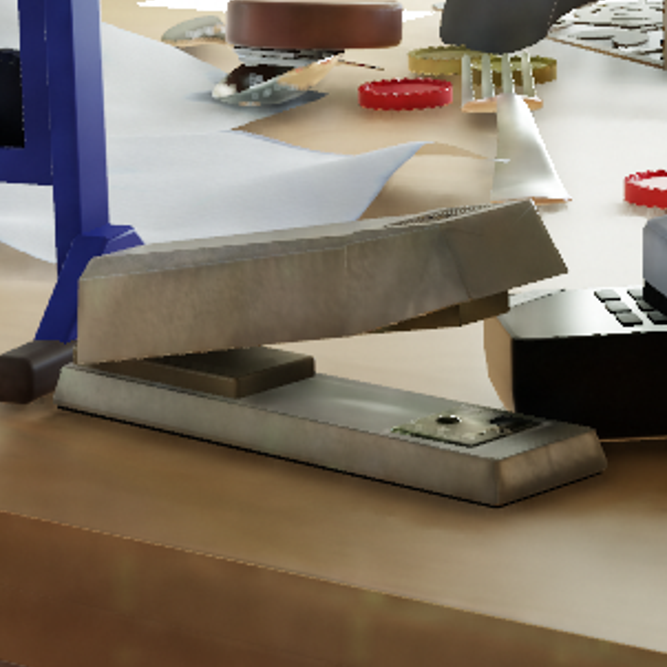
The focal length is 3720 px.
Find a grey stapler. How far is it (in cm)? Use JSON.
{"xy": [191, 361], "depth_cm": 88.0}
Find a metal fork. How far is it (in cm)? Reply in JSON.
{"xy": [524, 151], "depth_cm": 114.5}
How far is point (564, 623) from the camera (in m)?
0.725
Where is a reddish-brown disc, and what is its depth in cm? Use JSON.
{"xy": [301, 32], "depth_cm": 127.6}
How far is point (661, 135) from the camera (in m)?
1.199
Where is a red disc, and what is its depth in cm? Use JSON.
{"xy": [646, 184], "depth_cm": 110.3}
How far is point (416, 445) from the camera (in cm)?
81.8
